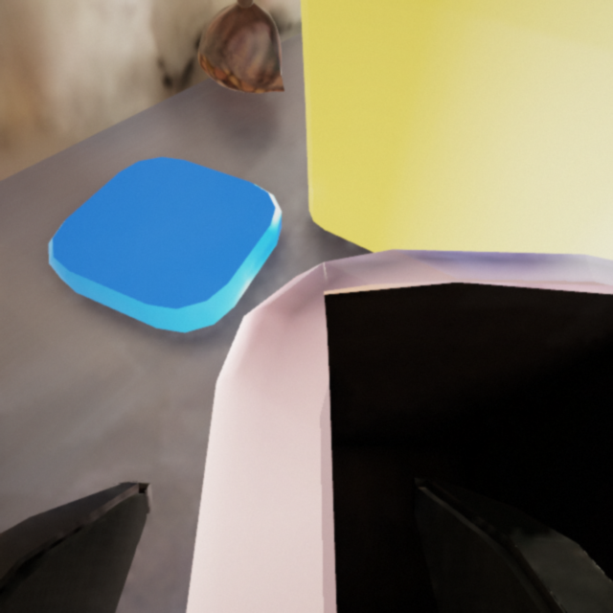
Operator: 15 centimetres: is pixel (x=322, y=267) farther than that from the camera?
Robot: no
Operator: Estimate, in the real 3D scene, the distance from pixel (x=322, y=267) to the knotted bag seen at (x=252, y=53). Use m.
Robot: They're about 0.280 metres apart.
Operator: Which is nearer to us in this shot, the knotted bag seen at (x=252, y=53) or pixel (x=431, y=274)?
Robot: Pretty sure it's pixel (x=431, y=274).
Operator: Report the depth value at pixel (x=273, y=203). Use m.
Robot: Its depth is about 0.233 metres.
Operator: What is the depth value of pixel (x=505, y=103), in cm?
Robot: It's roughly 13.7 centimetres from the lens.
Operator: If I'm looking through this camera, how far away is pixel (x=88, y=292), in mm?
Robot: Roughly 203 millimetres from the viewpoint.
